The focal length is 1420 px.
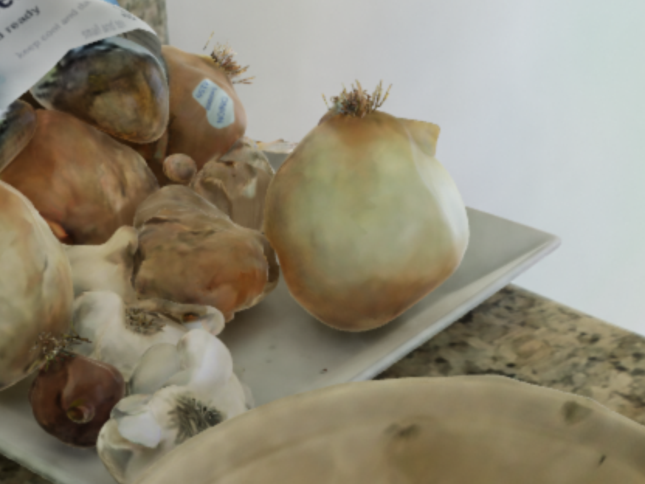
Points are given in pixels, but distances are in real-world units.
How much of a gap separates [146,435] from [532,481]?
135 mm

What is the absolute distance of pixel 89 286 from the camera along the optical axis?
0.606 meters

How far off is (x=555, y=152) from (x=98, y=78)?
0.632 m

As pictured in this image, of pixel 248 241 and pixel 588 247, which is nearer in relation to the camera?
pixel 248 241

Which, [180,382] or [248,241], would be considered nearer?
[180,382]

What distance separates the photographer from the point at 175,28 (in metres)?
0.849

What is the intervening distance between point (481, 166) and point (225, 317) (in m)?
0.547

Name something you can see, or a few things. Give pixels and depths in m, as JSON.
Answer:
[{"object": "shallot", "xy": [79, 416], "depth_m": 0.521}]

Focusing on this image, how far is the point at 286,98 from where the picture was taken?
36.92 inches

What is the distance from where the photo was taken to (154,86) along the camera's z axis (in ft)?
2.178

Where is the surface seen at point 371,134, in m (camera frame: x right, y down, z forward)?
(0.021, -0.046, 0.611)

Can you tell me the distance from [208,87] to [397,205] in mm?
167

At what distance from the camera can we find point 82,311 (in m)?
0.582

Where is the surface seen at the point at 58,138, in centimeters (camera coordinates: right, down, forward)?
(-12.0, -4.7, 65.1)

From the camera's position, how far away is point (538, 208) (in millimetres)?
1214

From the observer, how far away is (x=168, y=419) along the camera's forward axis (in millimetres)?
505

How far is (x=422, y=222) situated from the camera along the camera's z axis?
597 mm
